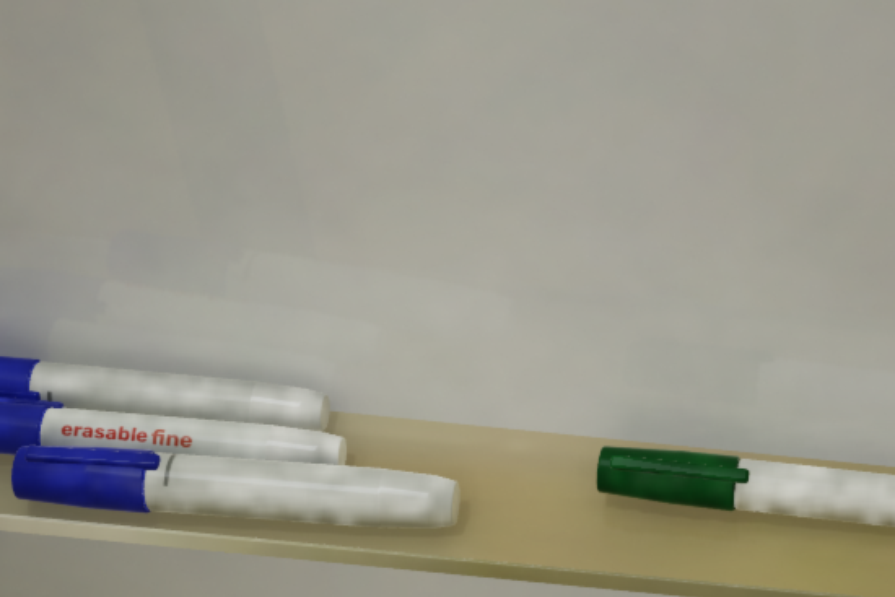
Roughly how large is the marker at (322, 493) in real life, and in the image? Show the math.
Physical size ≈ 9.9 cm
Edges: (143, 480), (458, 503)
Size in pixels = √((458 - 143)² + (503 - 480)²) = 316 px
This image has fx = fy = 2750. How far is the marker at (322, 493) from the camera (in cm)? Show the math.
Distance from the camera = focal length × physical size / size in pixels = 2750 × 9.9 / 316 = 86.2 cm
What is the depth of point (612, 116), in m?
0.771
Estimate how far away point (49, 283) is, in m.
0.873
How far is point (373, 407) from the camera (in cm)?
88.7
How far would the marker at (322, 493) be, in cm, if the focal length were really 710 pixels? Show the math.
Distance from the camera = focal length × physical size / size in pixels = 710 × 9.9 / 316 = 22.2 cm
